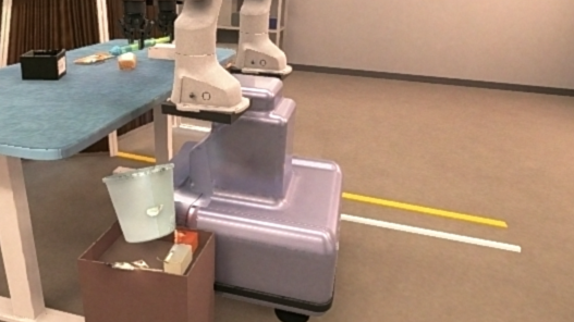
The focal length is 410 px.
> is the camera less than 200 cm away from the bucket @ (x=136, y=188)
yep
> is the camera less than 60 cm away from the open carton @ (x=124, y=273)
nope
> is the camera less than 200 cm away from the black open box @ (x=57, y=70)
yep
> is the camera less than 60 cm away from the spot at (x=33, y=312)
nope
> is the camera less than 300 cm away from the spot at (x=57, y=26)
yep
